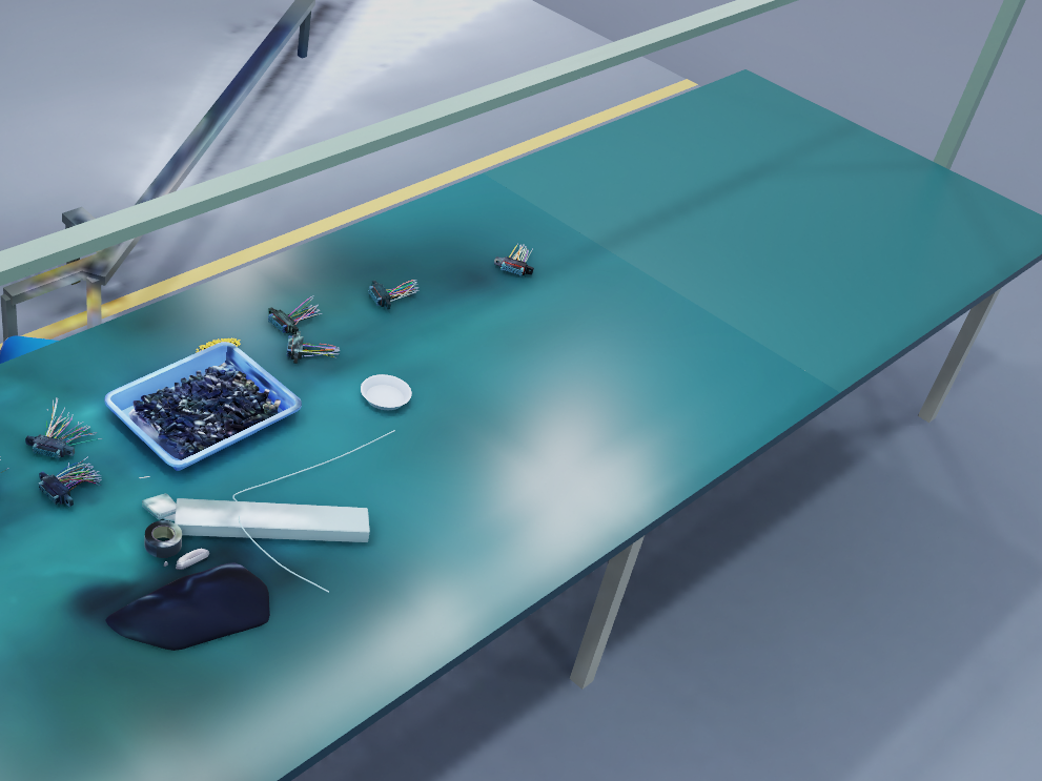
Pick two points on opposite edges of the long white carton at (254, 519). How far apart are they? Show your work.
True span ≈ 39.0 cm
Edge pixels: (149, 512), (368, 528)
Span in the image = √((368 − 149)² + (528 − 512)²) = 220 px
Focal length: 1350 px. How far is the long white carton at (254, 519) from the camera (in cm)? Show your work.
Distance = focal length × true span / span in the image = 1350 × 39.0 / 220 = 239.3 cm
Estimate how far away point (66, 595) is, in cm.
224.7
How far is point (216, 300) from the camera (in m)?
2.931
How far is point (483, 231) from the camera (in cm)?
327.6
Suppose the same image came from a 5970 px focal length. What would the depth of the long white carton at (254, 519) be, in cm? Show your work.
Distance = focal length × true span / span in the image = 5970 × 39.0 / 220 = 1058.3 cm
